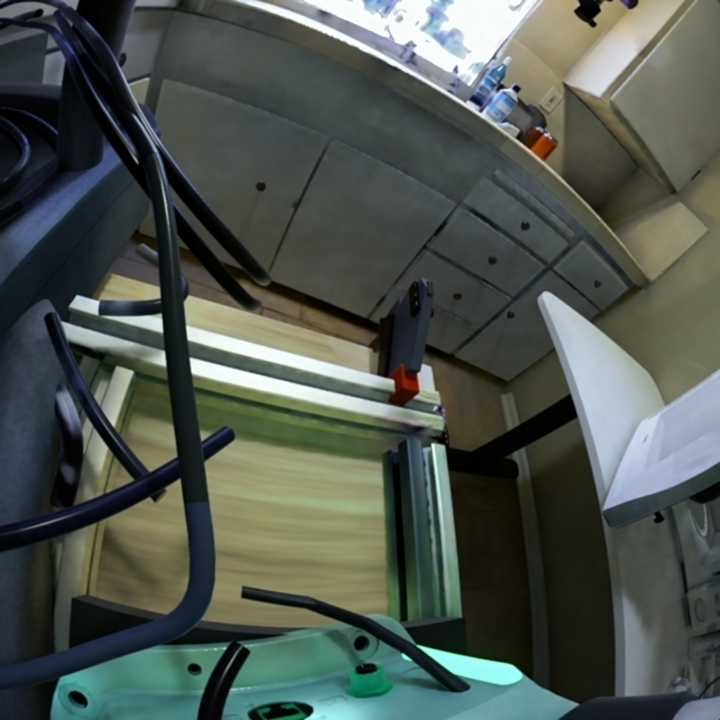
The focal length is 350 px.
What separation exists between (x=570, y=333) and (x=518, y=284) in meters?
0.614

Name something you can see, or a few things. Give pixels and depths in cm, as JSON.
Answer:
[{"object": "bottle", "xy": [481, 98], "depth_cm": 88.0}]

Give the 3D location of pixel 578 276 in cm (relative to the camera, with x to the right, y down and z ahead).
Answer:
(84.9, -32.4, 115.5)

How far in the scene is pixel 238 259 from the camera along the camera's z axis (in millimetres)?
106

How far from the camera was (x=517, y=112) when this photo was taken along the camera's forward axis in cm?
97.4

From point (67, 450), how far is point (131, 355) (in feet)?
0.255

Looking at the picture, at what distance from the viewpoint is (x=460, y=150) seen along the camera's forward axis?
866 millimetres

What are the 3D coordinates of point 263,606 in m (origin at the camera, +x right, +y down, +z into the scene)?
(-0.060, 0.153, 0.175)

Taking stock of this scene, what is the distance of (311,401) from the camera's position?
232mm

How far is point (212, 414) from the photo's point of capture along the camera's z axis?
23.1cm

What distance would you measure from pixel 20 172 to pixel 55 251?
6.5 centimetres

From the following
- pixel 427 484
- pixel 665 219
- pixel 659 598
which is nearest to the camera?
pixel 427 484

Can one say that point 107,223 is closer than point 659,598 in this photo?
Yes

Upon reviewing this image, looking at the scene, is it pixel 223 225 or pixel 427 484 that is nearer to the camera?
pixel 223 225

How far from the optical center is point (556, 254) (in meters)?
1.093

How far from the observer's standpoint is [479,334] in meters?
1.459

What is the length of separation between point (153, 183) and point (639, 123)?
5.080 ft

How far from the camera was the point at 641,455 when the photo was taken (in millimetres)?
423
